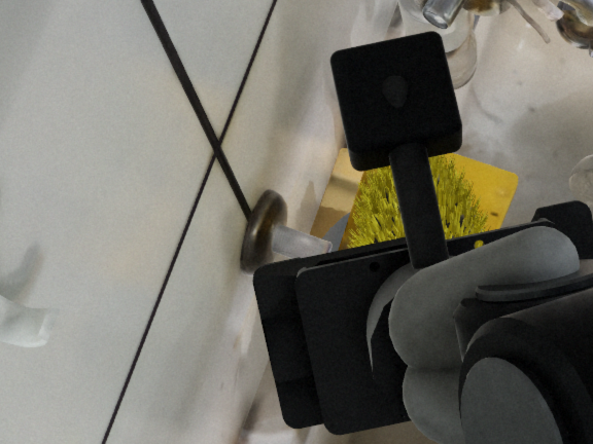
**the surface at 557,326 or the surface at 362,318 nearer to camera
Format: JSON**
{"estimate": "surface at 557,326"}

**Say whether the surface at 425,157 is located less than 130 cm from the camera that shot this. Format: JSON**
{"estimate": true}

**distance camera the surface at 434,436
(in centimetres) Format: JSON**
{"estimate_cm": 46.3}

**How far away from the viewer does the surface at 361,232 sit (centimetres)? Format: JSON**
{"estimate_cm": 64.8}

